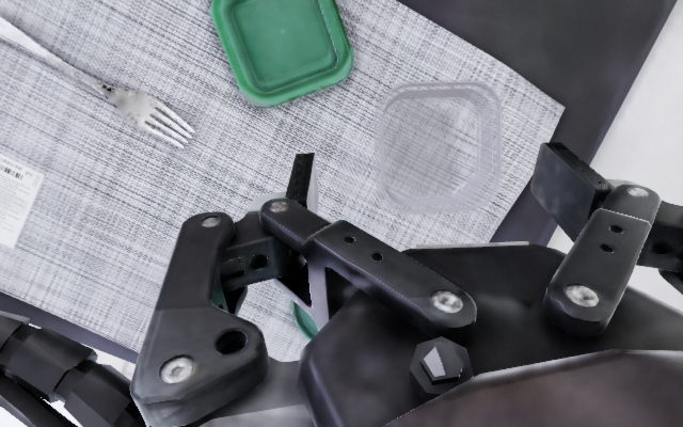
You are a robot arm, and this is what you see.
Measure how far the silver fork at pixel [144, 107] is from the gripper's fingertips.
~22.3 cm
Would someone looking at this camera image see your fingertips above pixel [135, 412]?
yes
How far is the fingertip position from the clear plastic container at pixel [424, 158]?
~14.8 cm
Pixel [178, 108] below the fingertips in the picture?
no
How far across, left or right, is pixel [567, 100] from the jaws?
14.8 cm to the right
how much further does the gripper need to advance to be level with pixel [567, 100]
~16.0 cm
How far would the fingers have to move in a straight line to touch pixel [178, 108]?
~20.8 cm
